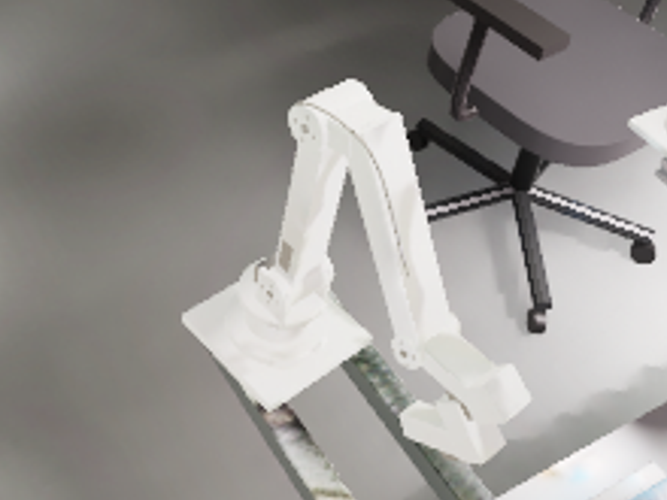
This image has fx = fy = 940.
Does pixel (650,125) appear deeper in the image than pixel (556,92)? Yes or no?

No.

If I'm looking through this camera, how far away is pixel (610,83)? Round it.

Approximately 183cm.

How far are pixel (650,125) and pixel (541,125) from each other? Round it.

Approximately 52cm.

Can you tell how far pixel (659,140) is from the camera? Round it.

Approximately 118cm.

